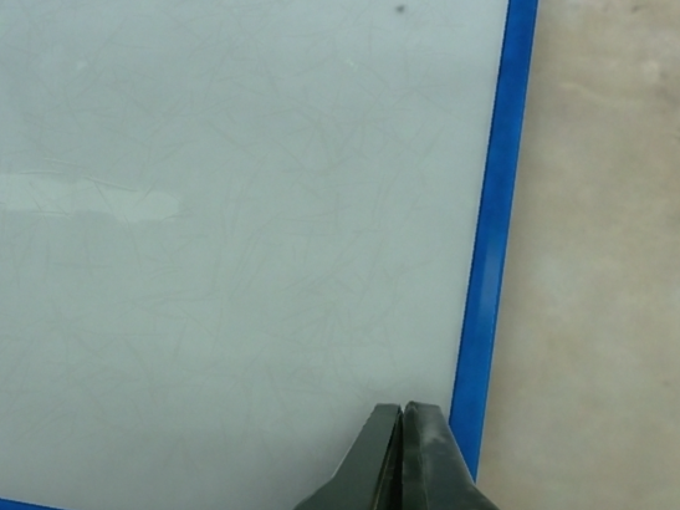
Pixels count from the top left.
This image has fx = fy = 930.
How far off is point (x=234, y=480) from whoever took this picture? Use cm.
Looks like 15.5 cm.
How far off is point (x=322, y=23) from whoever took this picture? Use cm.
Looks like 18.9 cm.
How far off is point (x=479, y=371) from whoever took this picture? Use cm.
Looks like 15.8 cm.
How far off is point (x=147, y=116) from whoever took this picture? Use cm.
Looks like 18.3 cm.
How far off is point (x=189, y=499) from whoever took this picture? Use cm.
Looks like 15.4 cm.
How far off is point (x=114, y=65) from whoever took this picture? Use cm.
Looks like 18.9 cm.
